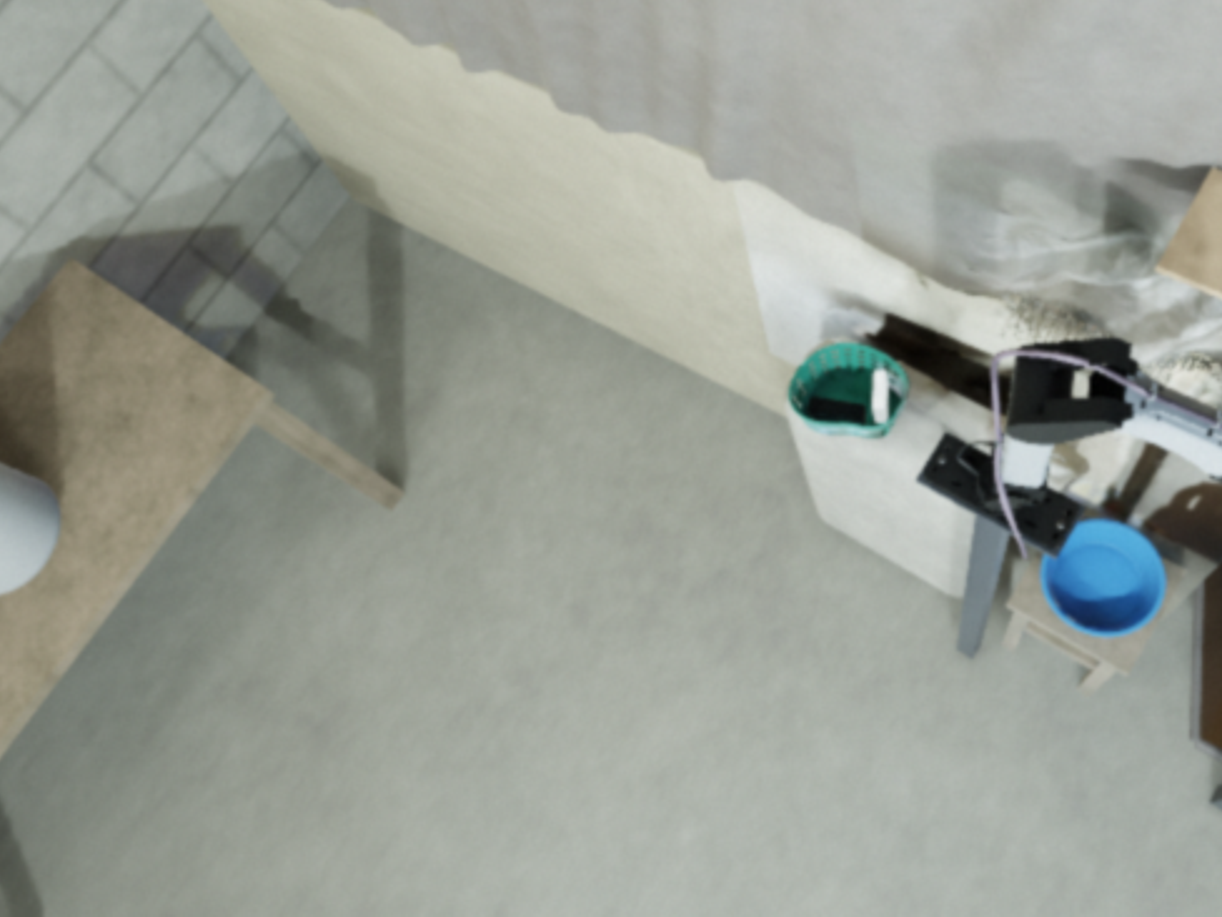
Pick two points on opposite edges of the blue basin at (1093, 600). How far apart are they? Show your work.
Real size: about 22.0 cm
Edges: (1063, 621), (1145, 538)
Size in pixels = sqrt((1145 - 1063)^2 + (621 - 538)^2) = 117 px
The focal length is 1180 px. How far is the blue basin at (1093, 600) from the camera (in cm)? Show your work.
Depth = focal length * real size / size in pixels = 1180 * 22.0 / 117 = 221.9 cm
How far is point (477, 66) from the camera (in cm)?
209.1
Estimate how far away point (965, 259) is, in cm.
170.8
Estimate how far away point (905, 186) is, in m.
1.632
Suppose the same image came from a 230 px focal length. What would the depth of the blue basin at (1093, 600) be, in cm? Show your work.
Depth = focal length * real size / size in pixels = 230 * 22.0 / 117 = 43.2 cm
